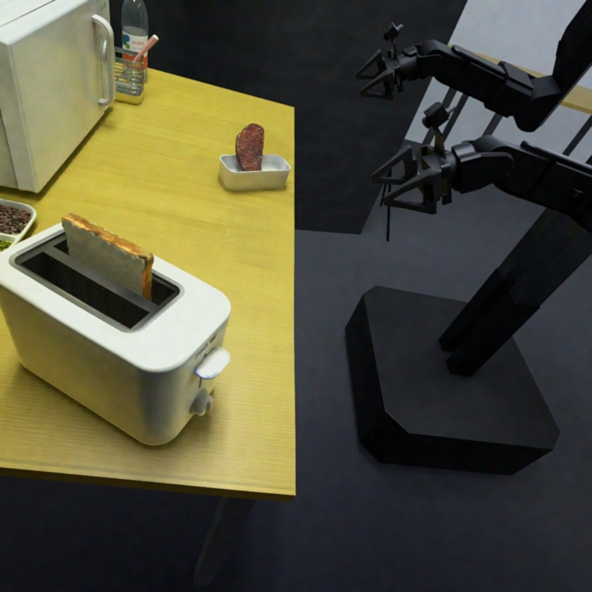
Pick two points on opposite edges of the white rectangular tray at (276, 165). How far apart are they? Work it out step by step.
Physical span ~ 15.8 cm
Edges: (218, 173), (289, 172)
Span in pixels = sqrt((289 - 218)**2 + (173 - 172)**2) = 71 px
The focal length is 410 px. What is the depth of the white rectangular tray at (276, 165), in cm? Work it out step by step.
Depth = focal length * physical span / span in pixels = 410 * 15.8 / 71 = 91.2 cm
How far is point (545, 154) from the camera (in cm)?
62.3
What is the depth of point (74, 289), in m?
0.447
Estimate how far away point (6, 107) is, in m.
0.599
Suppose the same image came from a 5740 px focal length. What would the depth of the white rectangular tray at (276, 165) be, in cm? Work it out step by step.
Depth = focal length * physical span / span in pixels = 5740 * 15.8 / 71 = 1277.4 cm
